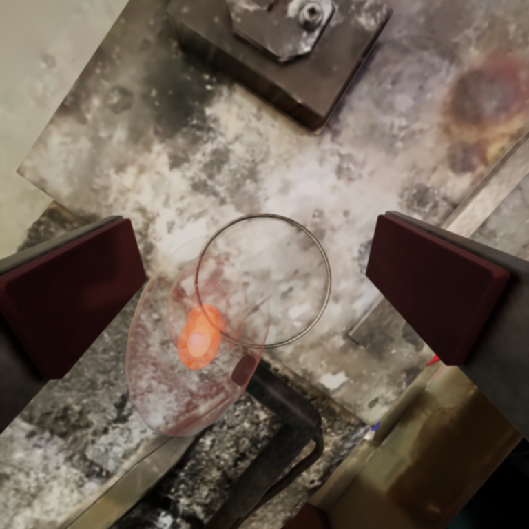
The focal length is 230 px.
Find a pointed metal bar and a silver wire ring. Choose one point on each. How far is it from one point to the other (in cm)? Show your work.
Pointed metal bar: at (135, 490), depth: about 10.9 cm
Silver wire ring: at (327, 294), depth: about 10.4 cm
Offset across the image: about 13.2 cm
Depth offset = 10.9 - 10.4 = 0.5 cm
Straight-line distance = sqrt(offset across the image^2 + depth offset^2) = sqrt(13.2^2 + 0.5^2) = 13.2 cm
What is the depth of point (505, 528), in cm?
39.2
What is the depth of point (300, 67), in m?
0.08
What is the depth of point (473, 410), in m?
0.29
